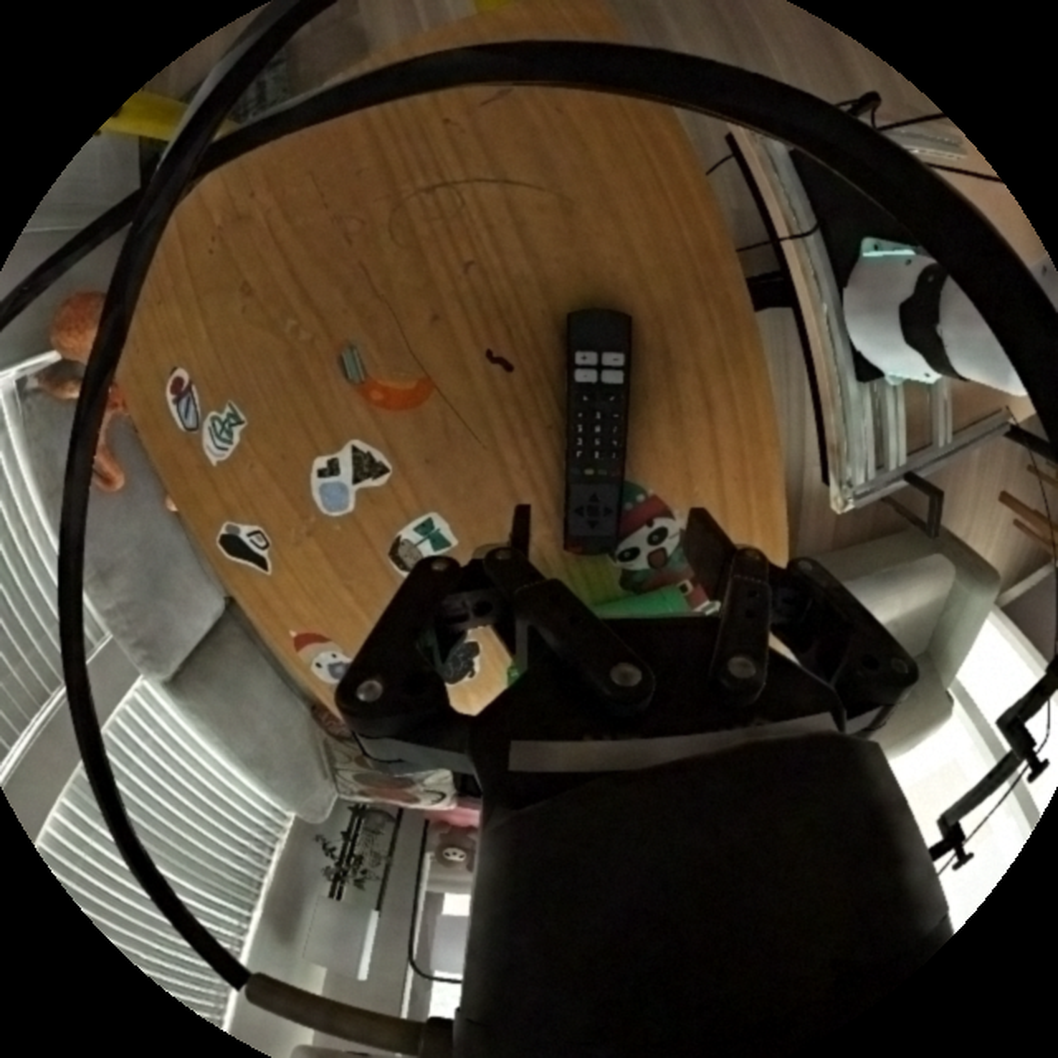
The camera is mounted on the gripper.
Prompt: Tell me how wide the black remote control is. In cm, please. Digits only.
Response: 3.7

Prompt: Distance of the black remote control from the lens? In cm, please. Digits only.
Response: 25.1

